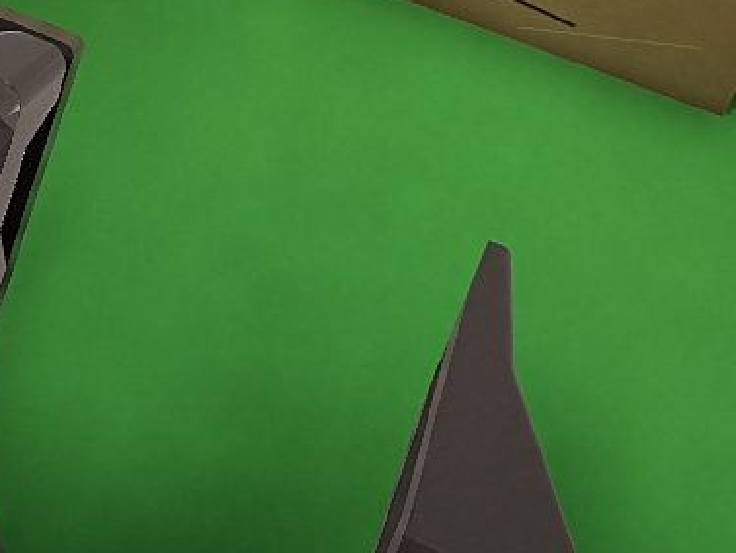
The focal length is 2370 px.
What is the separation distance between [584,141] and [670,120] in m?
0.017

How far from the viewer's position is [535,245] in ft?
1.464

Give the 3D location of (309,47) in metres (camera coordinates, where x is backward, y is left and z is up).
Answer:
(-0.457, 0.011, 0.044)

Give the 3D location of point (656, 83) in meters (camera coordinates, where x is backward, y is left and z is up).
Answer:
(-0.455, -0.055, 0.037)

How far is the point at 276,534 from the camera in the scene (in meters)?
0.425

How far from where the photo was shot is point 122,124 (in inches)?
17.71

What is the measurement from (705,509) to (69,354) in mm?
118

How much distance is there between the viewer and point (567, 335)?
44.1 cm

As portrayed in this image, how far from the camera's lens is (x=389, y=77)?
45.6 centimetres

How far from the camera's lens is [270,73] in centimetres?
45.5

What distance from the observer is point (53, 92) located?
0.633 ft

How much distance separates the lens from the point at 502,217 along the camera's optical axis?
448 mm

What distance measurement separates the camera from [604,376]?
17.26 inches

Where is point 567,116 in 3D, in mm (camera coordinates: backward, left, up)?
(-456, -38, 31)

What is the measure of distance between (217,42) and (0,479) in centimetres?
9.5
